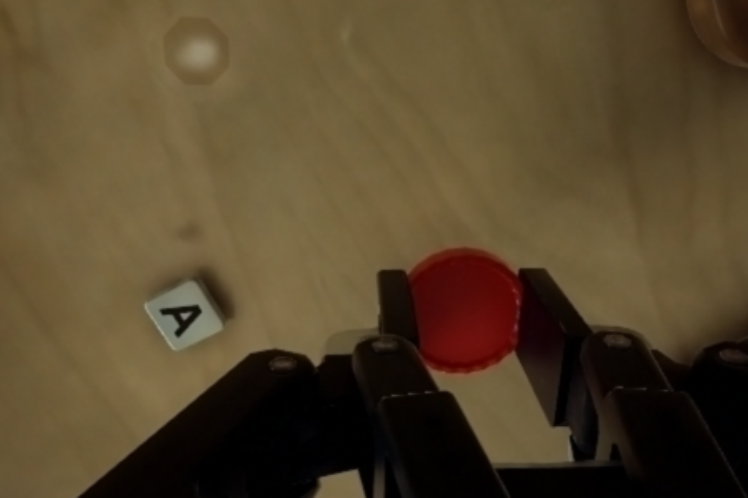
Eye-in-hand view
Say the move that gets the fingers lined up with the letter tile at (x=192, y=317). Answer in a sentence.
Before approaching the letter tile at (x=192, y=317), the arm must first move 75 millimeters left and 21 millimeters down.

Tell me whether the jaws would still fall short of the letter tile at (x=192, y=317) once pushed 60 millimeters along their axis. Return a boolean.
false

